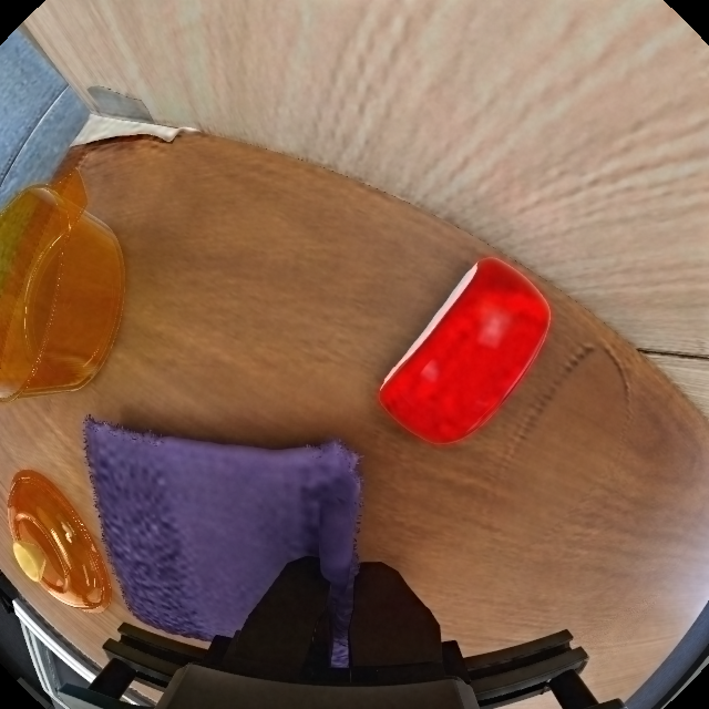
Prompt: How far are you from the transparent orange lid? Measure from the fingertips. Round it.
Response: 15 centimetres.

